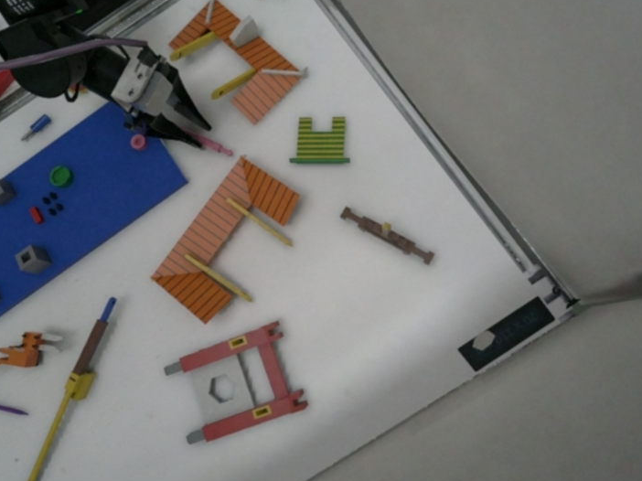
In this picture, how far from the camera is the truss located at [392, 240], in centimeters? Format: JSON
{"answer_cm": 55.6}
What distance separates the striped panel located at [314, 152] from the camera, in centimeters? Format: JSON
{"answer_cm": 62.2}
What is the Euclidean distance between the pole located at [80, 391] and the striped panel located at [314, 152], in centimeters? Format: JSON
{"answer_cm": 45.7}
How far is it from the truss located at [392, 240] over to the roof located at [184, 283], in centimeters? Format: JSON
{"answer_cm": 27.8}
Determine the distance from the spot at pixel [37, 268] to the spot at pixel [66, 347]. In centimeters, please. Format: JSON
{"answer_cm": 12.1}
